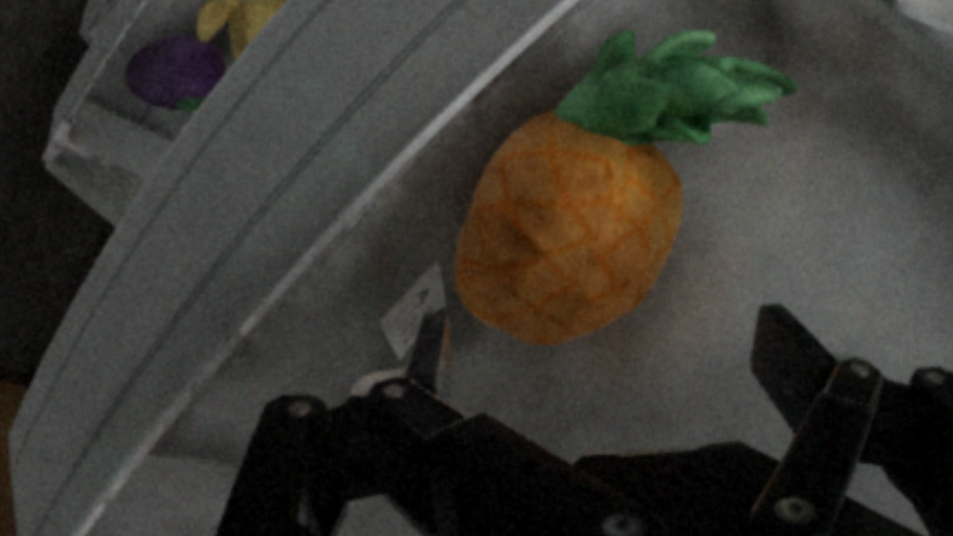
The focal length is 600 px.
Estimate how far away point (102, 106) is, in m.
0.424
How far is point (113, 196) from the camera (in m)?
0.435
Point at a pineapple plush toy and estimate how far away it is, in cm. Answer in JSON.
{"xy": [576, 198], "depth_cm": 18.9}
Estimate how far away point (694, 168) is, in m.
0.264
